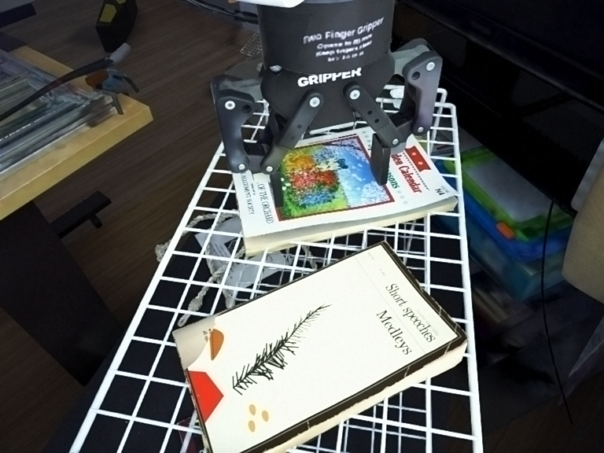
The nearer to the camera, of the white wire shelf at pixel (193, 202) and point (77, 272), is the white wire shelf at pixel (193, 202).
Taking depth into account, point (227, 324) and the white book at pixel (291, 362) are 6 cm apart.
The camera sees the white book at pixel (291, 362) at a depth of 29 cm.
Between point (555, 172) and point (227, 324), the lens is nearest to point (227, 324).
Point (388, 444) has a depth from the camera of 62 cm.
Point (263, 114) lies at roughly 51 cm from the camera.
